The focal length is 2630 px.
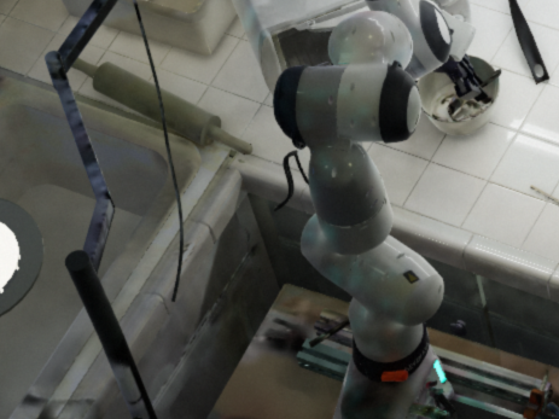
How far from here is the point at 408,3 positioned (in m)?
4.198

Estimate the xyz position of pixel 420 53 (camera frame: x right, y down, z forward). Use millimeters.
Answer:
(224, -247, 4176)

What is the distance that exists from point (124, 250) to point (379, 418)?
560 millimetres

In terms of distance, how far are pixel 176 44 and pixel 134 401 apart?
76.4 cm

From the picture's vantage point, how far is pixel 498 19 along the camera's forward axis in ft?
15.159

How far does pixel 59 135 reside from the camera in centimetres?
472.5

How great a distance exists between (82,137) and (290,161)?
514mm

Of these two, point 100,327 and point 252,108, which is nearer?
point 100,327

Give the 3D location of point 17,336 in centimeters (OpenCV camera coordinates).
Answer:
(-46.5, 22.5, 467.5)

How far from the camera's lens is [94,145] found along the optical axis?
468.6 cm

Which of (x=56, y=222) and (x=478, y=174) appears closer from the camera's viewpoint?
(x=478, y=174)

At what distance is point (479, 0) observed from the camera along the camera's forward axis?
183.21 inches

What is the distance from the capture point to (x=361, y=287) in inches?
158.52

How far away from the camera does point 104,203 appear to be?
13.274 ft

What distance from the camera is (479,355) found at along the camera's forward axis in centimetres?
439.8

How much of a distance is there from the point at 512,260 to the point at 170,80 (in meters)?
0.749
